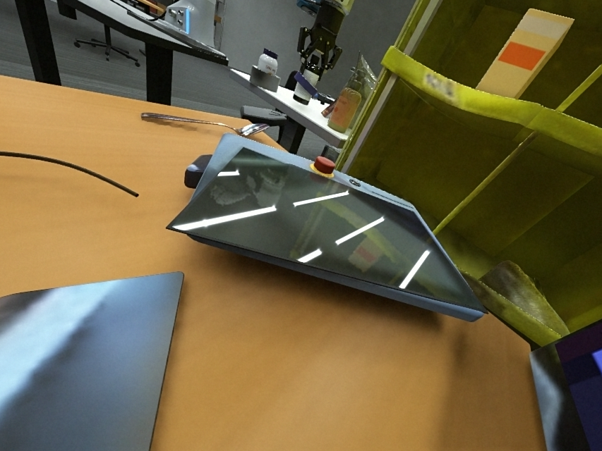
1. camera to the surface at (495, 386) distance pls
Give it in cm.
17.6
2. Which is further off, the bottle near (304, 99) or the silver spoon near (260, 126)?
bottle
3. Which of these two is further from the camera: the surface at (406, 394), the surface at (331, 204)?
surface at (331, 204)
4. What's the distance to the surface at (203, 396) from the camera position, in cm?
10.7
